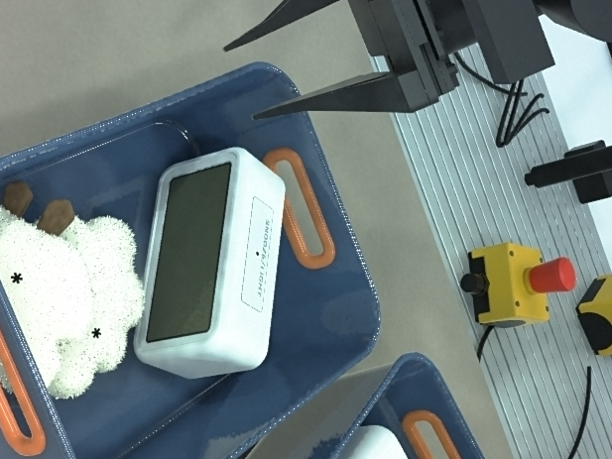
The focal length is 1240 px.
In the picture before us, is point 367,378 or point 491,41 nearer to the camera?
point 491,41

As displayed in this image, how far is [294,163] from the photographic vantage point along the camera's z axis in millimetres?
806

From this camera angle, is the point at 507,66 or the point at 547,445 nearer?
the point at 507,66

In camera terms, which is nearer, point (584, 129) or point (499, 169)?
point (499, 169)

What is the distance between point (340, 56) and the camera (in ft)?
3.30

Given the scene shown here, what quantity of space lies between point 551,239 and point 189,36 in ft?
2.45

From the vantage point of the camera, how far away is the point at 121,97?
31.70 inches

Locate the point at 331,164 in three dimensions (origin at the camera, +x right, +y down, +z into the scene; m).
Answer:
(0.020, -0.051, 0.967)

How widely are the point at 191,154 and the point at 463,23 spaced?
0.806 feet

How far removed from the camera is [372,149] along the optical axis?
3.327 feet

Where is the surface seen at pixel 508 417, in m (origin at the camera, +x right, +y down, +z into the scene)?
(0.218, 0.203, 1.332)

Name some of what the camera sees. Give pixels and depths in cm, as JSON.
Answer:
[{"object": "white digital clock", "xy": [213, 255], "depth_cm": 74.5}]

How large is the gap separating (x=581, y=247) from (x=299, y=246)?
808mm

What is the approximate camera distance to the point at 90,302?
2.114 feet

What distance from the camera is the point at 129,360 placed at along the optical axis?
75.8cm

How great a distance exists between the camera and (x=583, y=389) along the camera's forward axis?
1.48 meters

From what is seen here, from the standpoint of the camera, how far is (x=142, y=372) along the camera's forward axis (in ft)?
2.51

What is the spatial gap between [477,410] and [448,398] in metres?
0.21
